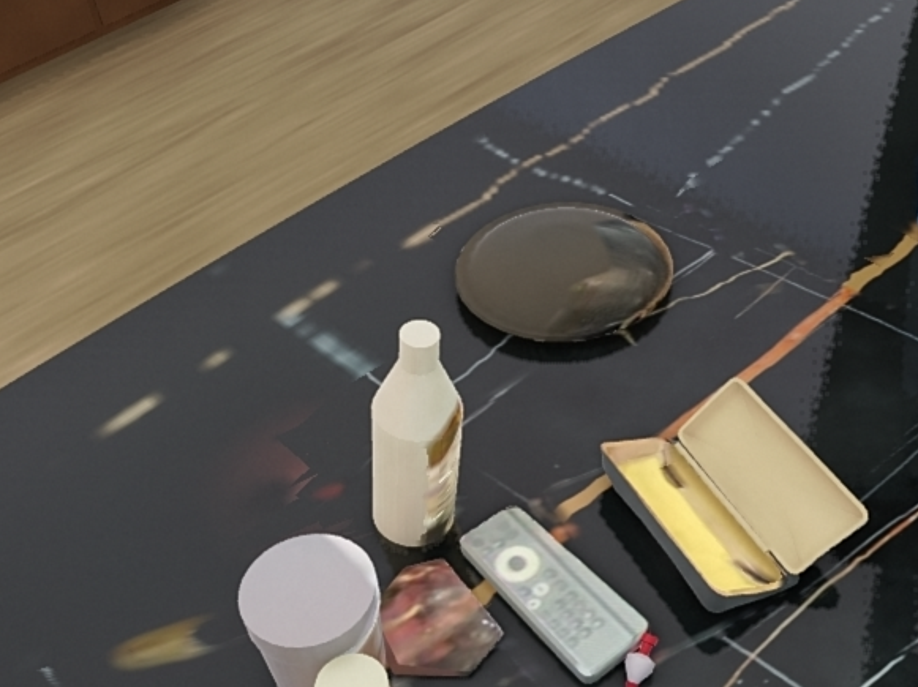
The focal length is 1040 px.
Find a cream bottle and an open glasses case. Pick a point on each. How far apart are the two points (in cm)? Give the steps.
Cream bottle: pixel (417, 447), depth ~ 71.5 cm
Open glasses case: pixel (724, 537), depth ~ 77.5 cm
Difference across the image ~ 23.9 cm
Depth difference = 77.5 - 71.5 = 6.0 cm
Straight-line distance = sqrt(difference across the image**2 + depth difference**2) = sqrt(23.9**2 + 6.0**2) = 24.6 cm
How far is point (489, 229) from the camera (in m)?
1.041
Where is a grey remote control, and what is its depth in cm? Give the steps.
Location: (564, 604)
Edges: (523, 619), (580, 562)
Size in the image = sqrt((580 - 523)**2 + (619 - 562)**2) = 81 px
Real size ~ 6.2 cm
Distance from the camera = focal length * real size / size in the image = 1040 * 6.2 / 81 = 79.6 cm
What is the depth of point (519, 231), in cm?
100.6
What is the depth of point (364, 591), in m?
0.668
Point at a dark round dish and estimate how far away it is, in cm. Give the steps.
Location: (590, 288)
Edges: (455, 272), (672, 272)
Size in the image = 672 - 455 = 217 px
Real size ~ 20.4 cm
Distance from the camera = focal length * real size / size in the image = 1040 * 20.4 / 217 = 97.8 cm
